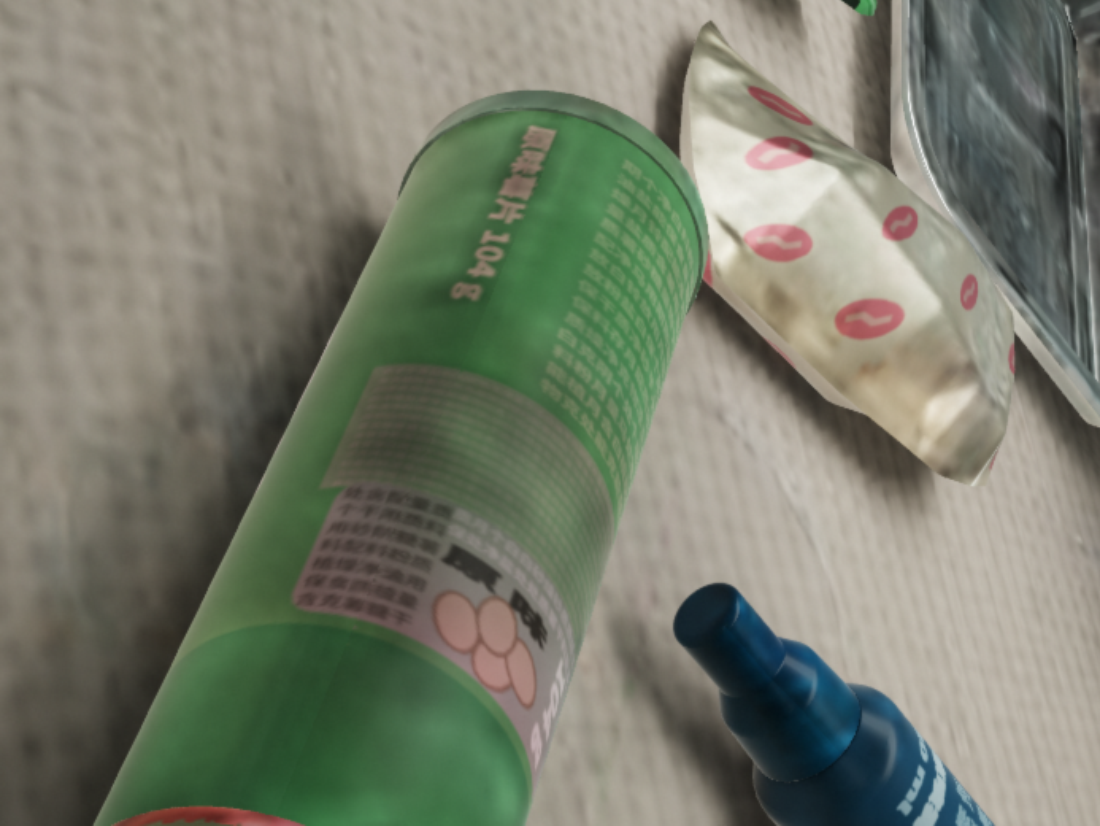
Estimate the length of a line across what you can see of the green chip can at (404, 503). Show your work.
True span ≈ 6.2 cm
Edges: (279, 442), (596, 597)
Span in pixels = √((596 - 279)² + (597 - 442)²) = 353 px
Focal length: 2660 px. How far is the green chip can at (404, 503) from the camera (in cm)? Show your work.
Distance from the camera = focal length × true span / span in pixels = 2660 × 6.2 / 353 = 46.7 cm
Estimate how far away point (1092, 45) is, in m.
1.042
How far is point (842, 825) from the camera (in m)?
0.602
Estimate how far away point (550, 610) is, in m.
0.443
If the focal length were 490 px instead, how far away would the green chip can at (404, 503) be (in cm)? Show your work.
Distance from the camera = focal length × true span / span in pixels = 490 × 6.2 / 353 = 8.6 cm
